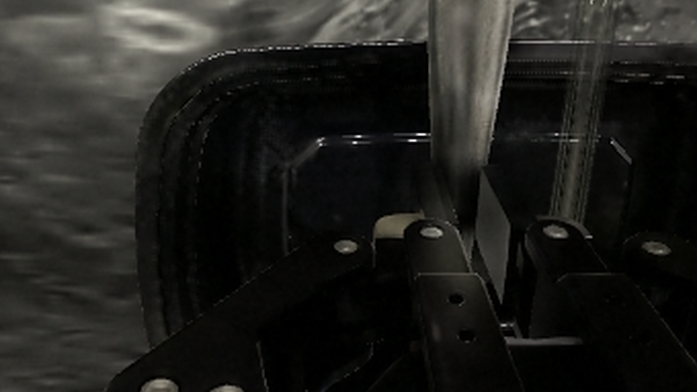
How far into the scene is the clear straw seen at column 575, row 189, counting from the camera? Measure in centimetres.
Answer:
17.4 cm
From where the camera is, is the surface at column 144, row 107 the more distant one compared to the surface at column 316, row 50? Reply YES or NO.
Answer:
YES
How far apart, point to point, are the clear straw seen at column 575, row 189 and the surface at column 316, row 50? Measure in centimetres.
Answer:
8.4 cm
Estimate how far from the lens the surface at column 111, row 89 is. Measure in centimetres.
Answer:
21.1 cm
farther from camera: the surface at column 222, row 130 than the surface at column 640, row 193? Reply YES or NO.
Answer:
NO
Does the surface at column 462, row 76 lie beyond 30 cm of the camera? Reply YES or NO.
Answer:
NO
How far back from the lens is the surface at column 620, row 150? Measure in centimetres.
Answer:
23.5 cm
